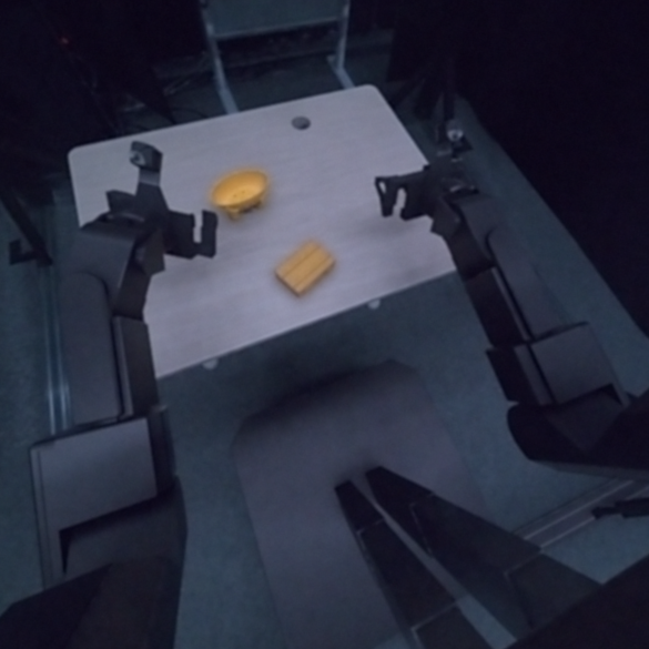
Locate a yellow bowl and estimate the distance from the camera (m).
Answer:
(235, 190), 0.605 m

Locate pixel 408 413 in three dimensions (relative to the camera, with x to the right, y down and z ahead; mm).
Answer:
(251, 268, 860)

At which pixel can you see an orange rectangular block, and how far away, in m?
(312,257), 0.560 m

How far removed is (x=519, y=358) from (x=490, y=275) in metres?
0.112

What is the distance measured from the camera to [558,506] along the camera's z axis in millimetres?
1042

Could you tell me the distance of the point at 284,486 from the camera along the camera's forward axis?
0.766m

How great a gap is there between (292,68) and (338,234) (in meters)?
1.818

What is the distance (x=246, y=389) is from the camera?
3.573ft

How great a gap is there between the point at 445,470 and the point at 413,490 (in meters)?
0.363

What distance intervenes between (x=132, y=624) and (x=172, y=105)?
2.139 m

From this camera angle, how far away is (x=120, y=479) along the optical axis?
0.852ft

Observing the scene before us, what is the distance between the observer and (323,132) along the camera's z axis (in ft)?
2.361

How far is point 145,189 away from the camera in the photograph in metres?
0.353

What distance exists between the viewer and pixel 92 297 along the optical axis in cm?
27.5

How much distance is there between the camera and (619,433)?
272 mm

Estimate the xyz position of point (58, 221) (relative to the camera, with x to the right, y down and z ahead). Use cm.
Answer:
(-122.5, -47.2, 126.6)

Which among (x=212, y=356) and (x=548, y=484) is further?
(x=548, y=484)

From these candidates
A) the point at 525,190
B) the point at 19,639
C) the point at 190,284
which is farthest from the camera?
the point at 525,190

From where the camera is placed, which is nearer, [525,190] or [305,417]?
[305,417]
